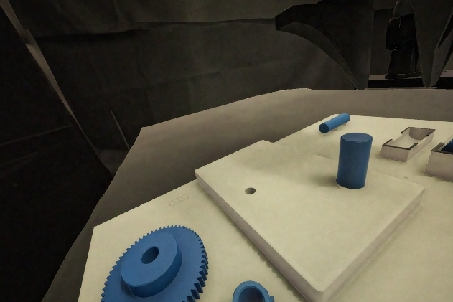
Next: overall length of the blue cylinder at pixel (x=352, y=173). approx. 39 mm
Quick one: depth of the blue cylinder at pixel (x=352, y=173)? approx. 115 mm
